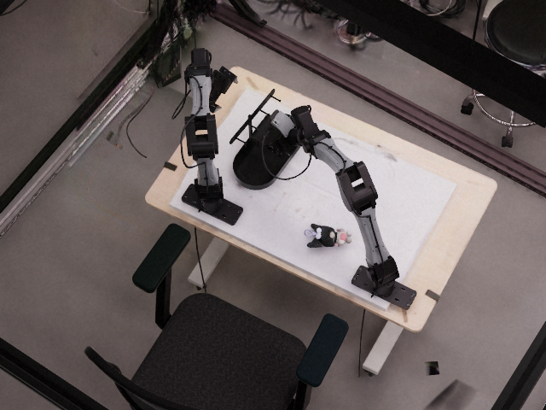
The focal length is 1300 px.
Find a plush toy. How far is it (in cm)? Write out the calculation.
Position in the image: (328, 238)
Edges: (306, 236), (350, 236)
Size in the image = 350 - 306 = 44 px
Physical size: about 14.0 cm
Distance from the camera = focal length * physical size / size in the image = 1300 * 14.0 / 44 = 413.6 cm
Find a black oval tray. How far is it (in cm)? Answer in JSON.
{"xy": [255, 176], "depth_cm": 423.2}
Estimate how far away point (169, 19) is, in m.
5.181
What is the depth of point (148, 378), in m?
4.125
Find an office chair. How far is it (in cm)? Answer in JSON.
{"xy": [188, 364], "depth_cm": 414.4}
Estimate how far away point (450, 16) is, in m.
5.271
